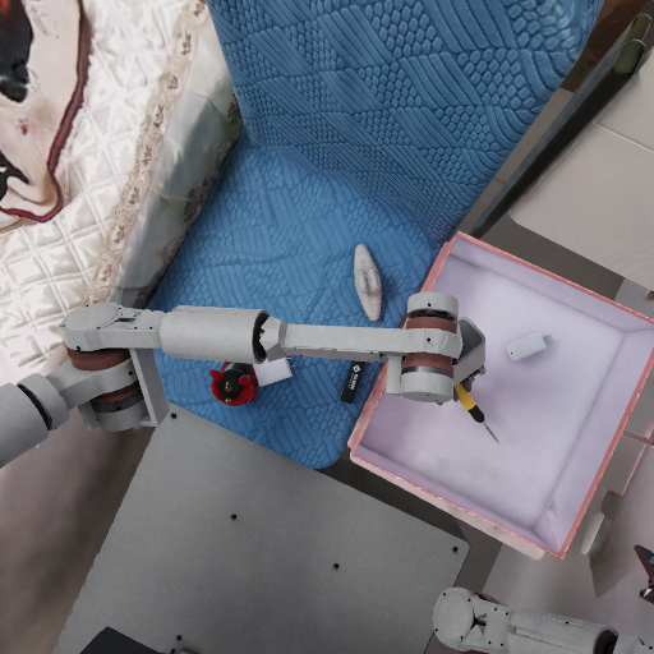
Any idea how far the small white charger at (x=517, y=353) is from the black rectangular bar at (x=355, y=367)? In metres, please.
0.241 m
The black rectangular bar at (x=355, y=367) is how far from the camera? In metres, please.
0.850 m
At what distance from the camera does the yellow handled screwdriver at (x=469, y=403) appear? In metres, please.
0.789 m
